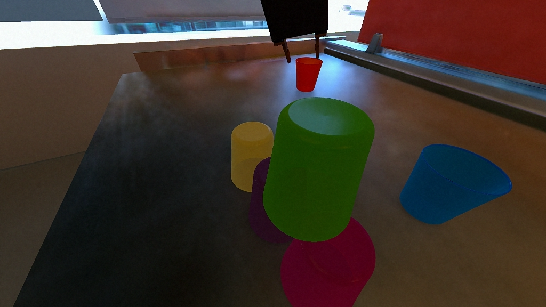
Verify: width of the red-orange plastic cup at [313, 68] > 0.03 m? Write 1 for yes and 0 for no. 1
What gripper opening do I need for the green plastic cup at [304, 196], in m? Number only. 0.06
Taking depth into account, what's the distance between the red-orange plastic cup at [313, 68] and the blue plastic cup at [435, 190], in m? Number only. 0.41
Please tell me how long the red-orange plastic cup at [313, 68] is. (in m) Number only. 0.11
